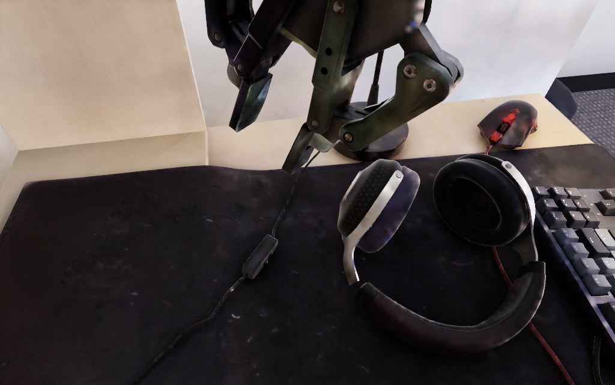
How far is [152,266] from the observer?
1.286 feet

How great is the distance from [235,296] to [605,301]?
36.2 cm

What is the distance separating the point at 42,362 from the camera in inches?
12.93

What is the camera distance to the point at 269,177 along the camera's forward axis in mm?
508

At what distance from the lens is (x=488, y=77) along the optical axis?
103.1 centimetres

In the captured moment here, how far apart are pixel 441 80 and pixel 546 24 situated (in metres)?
1.031

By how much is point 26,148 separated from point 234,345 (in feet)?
1.341

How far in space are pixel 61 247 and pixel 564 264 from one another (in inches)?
21.00

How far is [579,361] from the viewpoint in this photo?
357mm

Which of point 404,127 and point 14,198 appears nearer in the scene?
point 14,198

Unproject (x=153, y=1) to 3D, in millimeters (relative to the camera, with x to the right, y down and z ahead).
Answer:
(-167, -207, 412)

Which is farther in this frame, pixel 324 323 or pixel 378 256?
pixel 378 256

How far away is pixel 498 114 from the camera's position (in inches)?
22.42

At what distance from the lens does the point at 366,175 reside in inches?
15.16

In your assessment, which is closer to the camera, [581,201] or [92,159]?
[581,201]

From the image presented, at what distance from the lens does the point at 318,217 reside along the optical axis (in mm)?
465

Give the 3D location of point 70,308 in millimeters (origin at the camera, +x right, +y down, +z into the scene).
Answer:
(-225, 110, 361)
